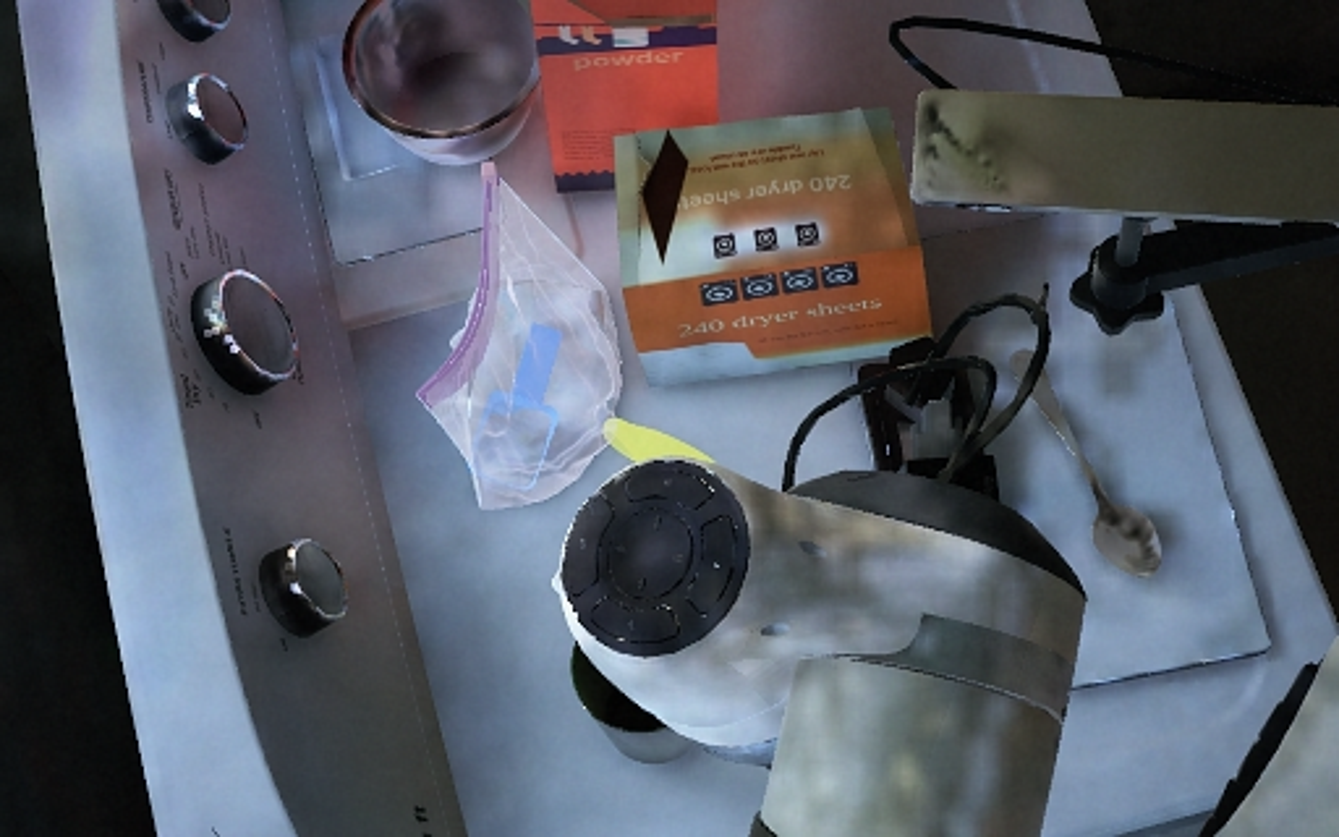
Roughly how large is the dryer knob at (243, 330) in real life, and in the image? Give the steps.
Actual size ≈ 6.8 cm
Edge pixels: (217, 277), (271, 386)
Apparent size = √((271 - 217)² + (386 - 277)²) = 122 px
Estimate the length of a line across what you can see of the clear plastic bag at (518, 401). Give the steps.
Actual size ≈ 17.0 cm
Edge pixels: (488, 509), (563, 246)
Apparent size = √((563 - 488)² + (509 - 246)²) = 273 px
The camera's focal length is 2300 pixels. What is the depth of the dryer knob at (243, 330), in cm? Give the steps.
Distance from the camera = focal length × actual size / apparent size = 2300 × 6.8 / 122 = 128.2 cm
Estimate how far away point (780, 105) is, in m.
1.463
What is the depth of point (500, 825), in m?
1.289
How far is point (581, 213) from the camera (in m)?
1.442
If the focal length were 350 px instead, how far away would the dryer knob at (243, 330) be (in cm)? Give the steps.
Distance from the camera = focal length × actual size / apparent size = 350 × 6.8 / 122 = 19.5 cm
